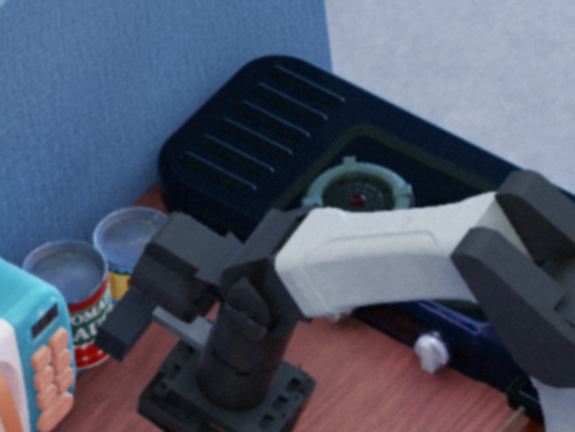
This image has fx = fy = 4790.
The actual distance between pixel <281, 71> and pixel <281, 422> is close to 0.45 m.
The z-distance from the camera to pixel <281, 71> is 3.88 m.
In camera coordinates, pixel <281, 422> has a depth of 3.53 m.
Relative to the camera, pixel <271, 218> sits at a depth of 3.41 m.
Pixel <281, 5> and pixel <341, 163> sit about 0.17 m from each other.
